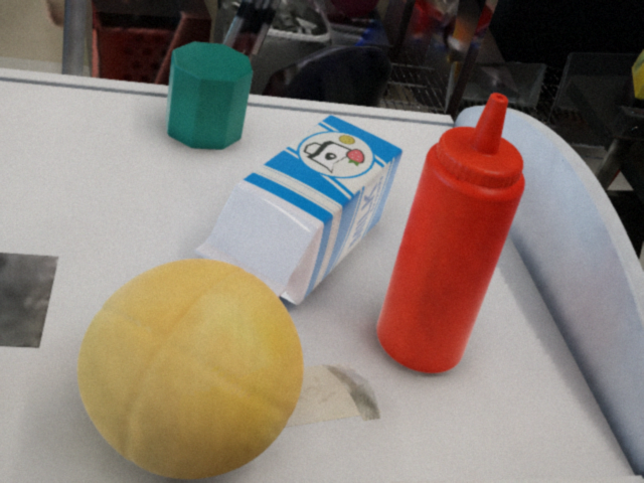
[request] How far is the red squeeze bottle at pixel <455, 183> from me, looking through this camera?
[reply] 25.3 cm.
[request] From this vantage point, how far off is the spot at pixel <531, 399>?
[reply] 30.4 cm.
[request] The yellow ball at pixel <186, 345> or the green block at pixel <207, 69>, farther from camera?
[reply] The green block.
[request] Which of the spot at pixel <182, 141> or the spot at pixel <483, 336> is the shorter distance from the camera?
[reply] The spot at pixel <483, 336>.
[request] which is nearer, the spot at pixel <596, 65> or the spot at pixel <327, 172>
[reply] The spot at pixel <327, 172>.
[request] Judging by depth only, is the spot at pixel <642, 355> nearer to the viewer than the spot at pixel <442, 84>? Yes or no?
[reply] Yes.
